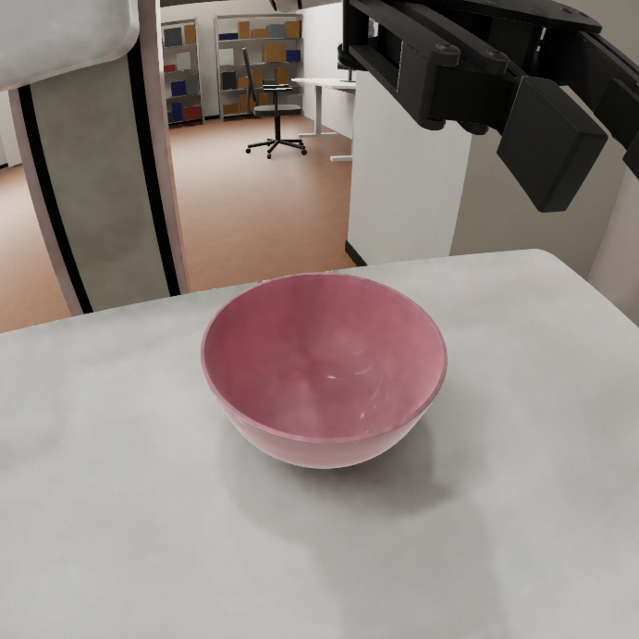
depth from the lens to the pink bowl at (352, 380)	0.292m
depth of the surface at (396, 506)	0.220m
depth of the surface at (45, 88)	0.378m
